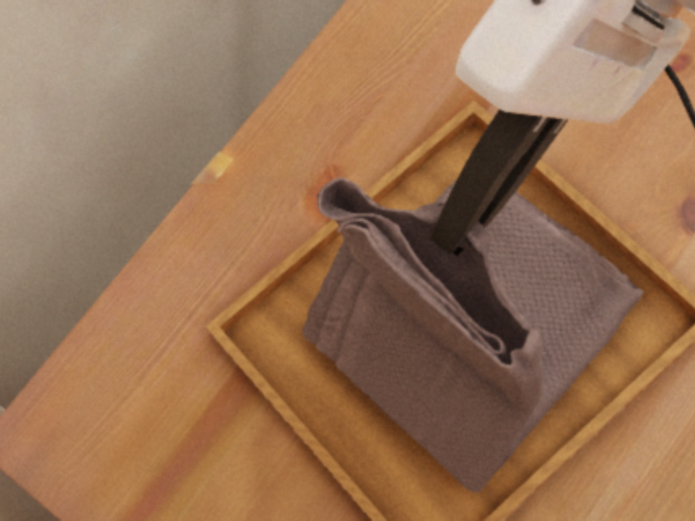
Camera distance of pixel (687, 258), in mm? Reply in plain English. -> Somewhere near 780 millimeters.
What distance is there between the towel at (529, 306) and pixel (33, 503), in mm? Reply in plain English. -> Close to 575 millimeters.
Length of the straight line joining the wooden tray wall at (238, 308) and pixel (656, 433), in mm? Reply in plain English. -> About 330 millimeters, straight-line.
What's the distance from my viewpoint to the towel at (529, 306), in mm? Reply in plain English. -> 757 millimeters.
Quick one: pixel (33, 503) or pixel (145, 266), which is farther out from the camera? Reply in plain English. -> The farther one is pixel (33, 503).
What is the depth value of the wooden tray wall at (238, 308), in mm? Reply in plain English. -> Approximately 781 millimeters.
How much distance separates the camera from pixel (624, 207), in mm? Reply in plain English. -> Around 802 millimeters.
Does pixel (303, 515) or pixel (191, 197) sit farther from the camera? Reply in plain English. -> Pixel (191, 197) is farther.
